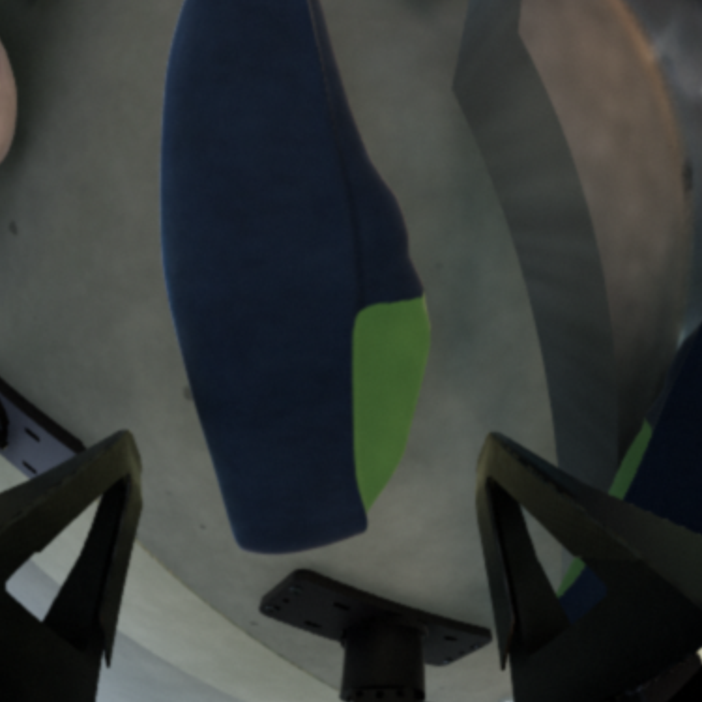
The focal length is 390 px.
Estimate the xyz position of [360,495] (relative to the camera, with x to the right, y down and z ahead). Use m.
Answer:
(0.005, 0.057, 0.148)

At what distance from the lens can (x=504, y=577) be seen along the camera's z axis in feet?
0.265

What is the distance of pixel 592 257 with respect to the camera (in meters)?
0.102

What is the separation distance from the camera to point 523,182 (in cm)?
12.4

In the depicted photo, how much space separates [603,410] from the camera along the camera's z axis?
5.09 inches

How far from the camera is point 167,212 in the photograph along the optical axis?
2.97 inches

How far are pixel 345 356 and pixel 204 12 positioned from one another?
93 millimetres

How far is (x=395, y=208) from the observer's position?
9.8cm

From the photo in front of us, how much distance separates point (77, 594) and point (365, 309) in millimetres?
104

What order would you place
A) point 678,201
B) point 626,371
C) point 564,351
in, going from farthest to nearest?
point 564,351
point 626,371
point 678,201

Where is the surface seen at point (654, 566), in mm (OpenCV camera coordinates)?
(47, 32, 41)

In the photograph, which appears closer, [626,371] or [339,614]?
[626,371]

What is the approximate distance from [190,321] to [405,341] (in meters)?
0.064

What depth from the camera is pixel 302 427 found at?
117 millimetres

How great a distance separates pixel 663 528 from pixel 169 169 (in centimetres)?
12.0

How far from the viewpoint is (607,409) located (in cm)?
12.6

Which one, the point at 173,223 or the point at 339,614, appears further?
the point at 339,614

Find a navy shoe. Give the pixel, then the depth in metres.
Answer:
(274, 161), 0.076 metres
